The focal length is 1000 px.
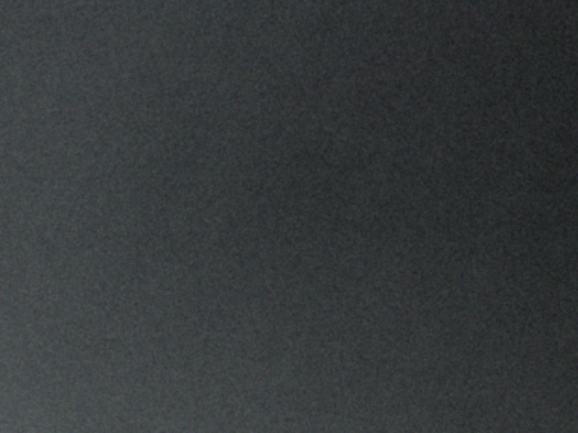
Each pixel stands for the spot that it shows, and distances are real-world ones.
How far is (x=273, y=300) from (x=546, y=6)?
6.9 cm

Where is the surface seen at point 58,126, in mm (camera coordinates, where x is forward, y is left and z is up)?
(174, 39, 15)

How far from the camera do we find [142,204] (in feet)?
0.562

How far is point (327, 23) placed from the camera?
17.2 cm

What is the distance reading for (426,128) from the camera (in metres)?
0.169

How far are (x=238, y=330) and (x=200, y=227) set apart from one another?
0.73 inches

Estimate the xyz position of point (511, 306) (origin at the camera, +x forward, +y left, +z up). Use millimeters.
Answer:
(164, -37, -15)

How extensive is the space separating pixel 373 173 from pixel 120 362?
0.173 ft

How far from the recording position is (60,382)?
169 millimetres

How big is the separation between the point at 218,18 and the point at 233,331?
0.054 metres

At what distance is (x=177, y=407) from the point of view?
167 millimetres

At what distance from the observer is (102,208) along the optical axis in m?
0.172

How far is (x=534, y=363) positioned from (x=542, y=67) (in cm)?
5.0

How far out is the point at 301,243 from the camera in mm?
168

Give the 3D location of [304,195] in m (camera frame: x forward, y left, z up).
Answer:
(0.169, -0.003, 0.004)

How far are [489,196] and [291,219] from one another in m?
0.034

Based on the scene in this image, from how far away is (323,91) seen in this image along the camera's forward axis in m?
0.171

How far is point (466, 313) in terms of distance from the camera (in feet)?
0.541
